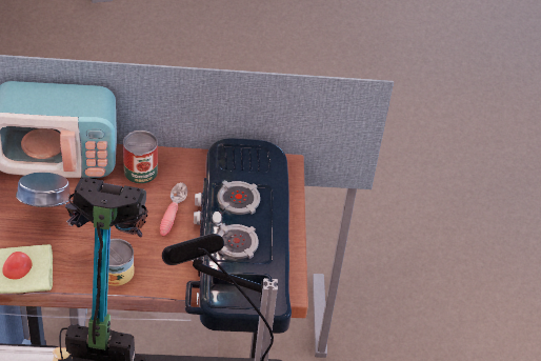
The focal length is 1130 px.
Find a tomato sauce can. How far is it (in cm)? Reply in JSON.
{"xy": [141, 167], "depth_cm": 217.0}
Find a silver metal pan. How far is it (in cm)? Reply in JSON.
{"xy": [31, 184], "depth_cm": 202.6}
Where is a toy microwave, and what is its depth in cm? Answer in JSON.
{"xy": [58, 123], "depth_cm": 208.4}
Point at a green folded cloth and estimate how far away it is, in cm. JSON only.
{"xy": [44, 271], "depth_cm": 202.3}
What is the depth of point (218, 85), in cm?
217.4
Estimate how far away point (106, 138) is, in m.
2.121
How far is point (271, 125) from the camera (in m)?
2.256
